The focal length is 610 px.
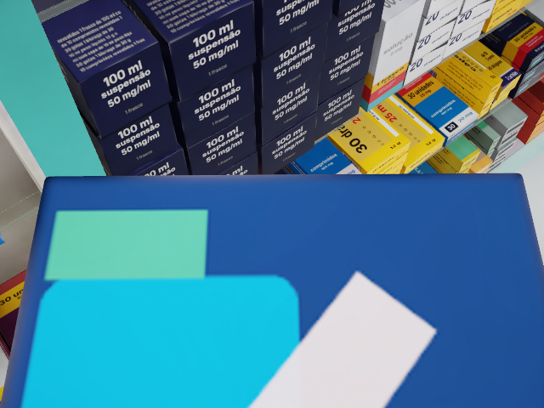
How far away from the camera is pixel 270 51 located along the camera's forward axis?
413 millimetres

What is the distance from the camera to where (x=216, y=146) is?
1.516 ft

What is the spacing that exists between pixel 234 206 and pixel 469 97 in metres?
0.875

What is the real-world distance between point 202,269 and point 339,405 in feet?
0.074

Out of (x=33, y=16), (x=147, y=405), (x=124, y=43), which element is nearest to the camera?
(x=147, y=405)

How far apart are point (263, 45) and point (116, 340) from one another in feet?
1.162

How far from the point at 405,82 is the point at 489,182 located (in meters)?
0.553

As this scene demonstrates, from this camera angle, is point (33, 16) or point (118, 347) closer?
point (118, 347)

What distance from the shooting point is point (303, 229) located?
7.6 centimetres

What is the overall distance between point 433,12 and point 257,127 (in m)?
0.188

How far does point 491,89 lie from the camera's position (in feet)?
2.775

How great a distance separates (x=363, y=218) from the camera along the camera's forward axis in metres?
0.077

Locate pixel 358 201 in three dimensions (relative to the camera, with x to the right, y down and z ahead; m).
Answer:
(0.011, 0.000, 0.078)

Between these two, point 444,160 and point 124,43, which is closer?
point 124,43

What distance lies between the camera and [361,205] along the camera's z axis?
7.8cm

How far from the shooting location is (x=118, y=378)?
68mm

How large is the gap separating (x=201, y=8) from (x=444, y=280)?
0.321 meters

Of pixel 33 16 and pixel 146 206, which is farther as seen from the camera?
pixel 33 16

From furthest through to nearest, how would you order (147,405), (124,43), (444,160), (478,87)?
(444,160)
(478,87)
(124,43)
(147,405)

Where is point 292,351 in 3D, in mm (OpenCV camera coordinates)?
(2, 17, 69)

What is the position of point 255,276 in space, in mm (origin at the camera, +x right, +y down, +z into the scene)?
(-2, 9, 73)

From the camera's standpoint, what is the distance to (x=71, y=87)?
362mm

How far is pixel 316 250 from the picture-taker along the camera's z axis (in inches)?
2.96
